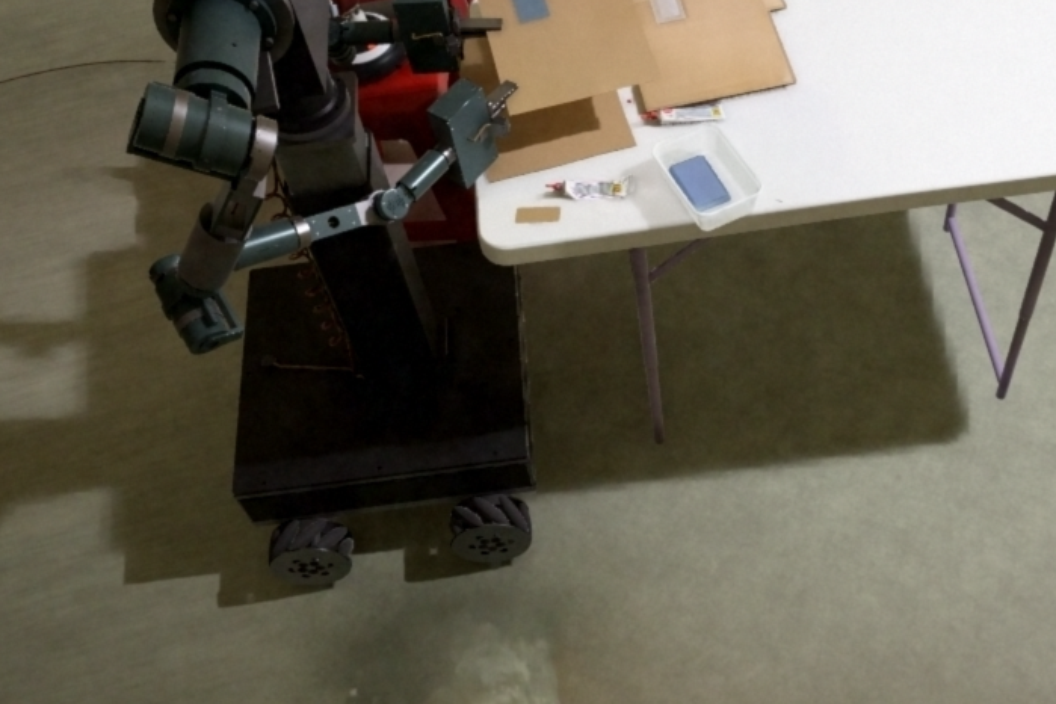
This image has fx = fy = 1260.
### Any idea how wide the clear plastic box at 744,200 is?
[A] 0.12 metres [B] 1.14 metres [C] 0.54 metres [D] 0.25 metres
[A]

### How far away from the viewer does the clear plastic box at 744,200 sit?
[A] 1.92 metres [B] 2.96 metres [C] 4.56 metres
[A]

